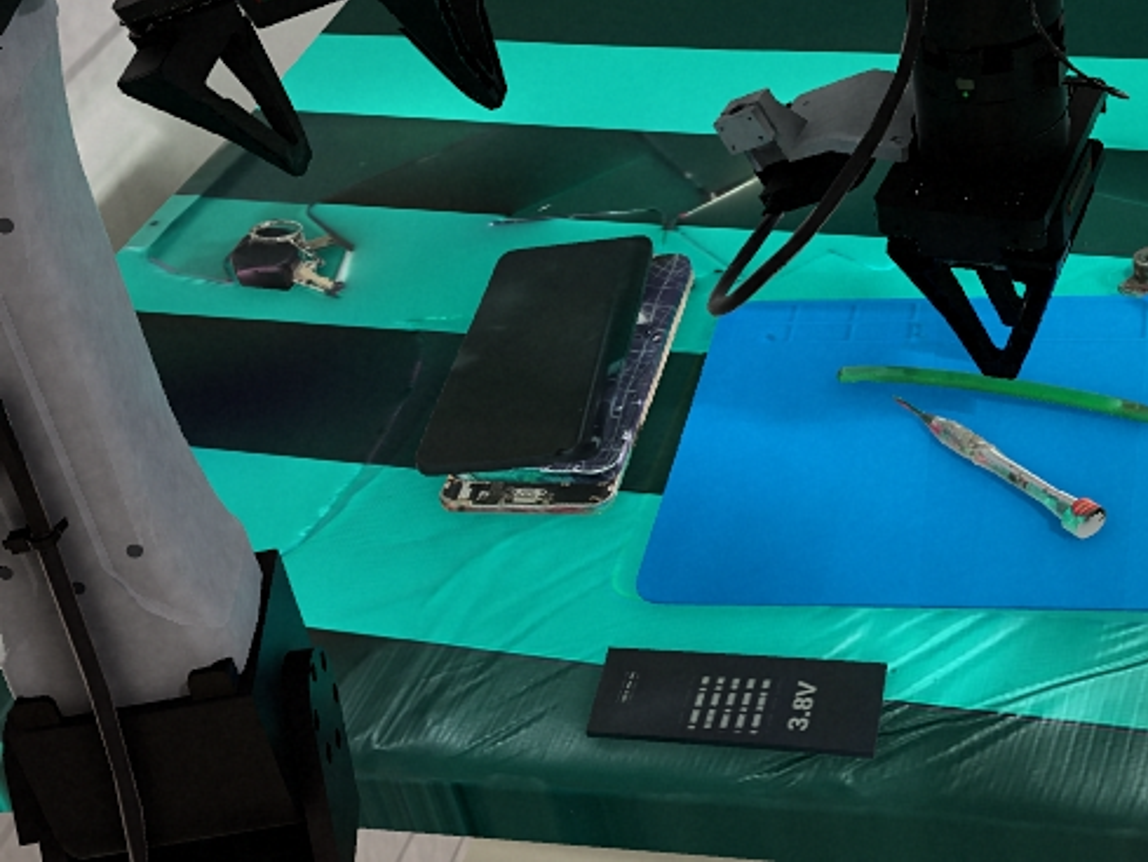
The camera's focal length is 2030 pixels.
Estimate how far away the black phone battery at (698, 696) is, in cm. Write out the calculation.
Real size ≈ 10.5 cm
Edges: (596, 689), (879, 710)
Size in pixels = √((879 - 596)² + (710 - 689)²) = 284 px
Distance from the camera = focal length × real size / size in pixels = 2030 × 10.5 / 284 = 75.1 cm
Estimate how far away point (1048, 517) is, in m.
0.780
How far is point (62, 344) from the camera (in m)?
0.484
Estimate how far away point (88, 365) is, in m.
0.490
